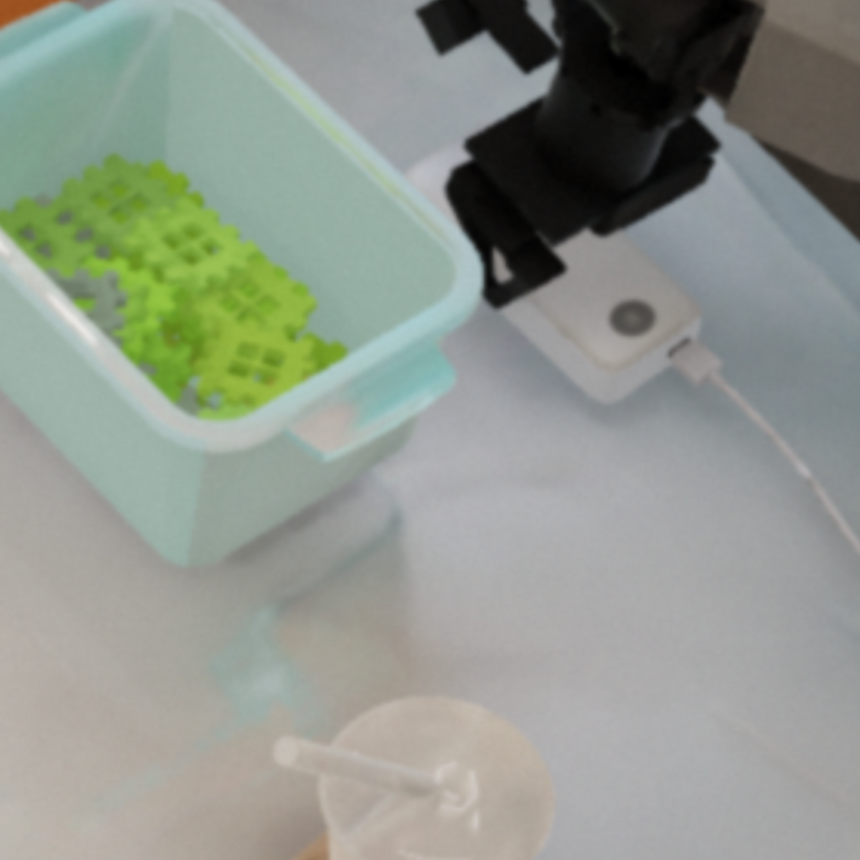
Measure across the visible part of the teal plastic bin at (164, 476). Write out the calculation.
Physical size ≈ 19.8 cm
Edges: (20, 409), (326, 103)
Size in the image = √((326 - 20)² + (409 - 103)²) = 433 px
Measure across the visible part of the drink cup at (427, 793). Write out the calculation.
Physical size ≈ 8.9 cm
Edges: (327, 793), (544, 793)
Size in the image = 544 - 327 = 217 px
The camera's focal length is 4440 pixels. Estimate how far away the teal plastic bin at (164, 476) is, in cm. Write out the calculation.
Depth = focal length × physical size / size in the image = 4440 × 19.8 / 433 = 203.0 cm
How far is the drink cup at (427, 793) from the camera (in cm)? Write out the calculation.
Depth = focal length × physical size / size in the image = 4440 × 8.9 / 217 = 182.1 cm
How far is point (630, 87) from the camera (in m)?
1.96
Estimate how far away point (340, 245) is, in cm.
205.8
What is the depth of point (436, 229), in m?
1.99
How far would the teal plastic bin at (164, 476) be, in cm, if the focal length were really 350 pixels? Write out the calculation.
Depth = focal length × physical size / size in the image = 350 × 19.8 / 433 = 16.0 cm
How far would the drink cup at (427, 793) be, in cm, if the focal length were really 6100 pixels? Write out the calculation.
Depth = focal length × physical size / size in the image = 6100 × 8.9 / 217 = 250.2 cm
